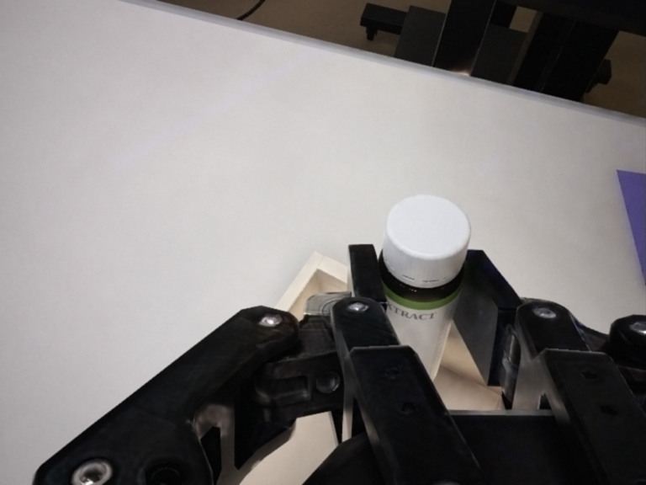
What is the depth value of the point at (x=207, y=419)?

97 mm

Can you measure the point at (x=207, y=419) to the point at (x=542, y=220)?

239 mm

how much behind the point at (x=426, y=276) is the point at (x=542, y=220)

150 mm

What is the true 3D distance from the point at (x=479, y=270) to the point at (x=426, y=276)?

18 mm

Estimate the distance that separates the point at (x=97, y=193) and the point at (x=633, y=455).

252 mm

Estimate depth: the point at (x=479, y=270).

153 mm

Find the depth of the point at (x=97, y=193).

278 mm

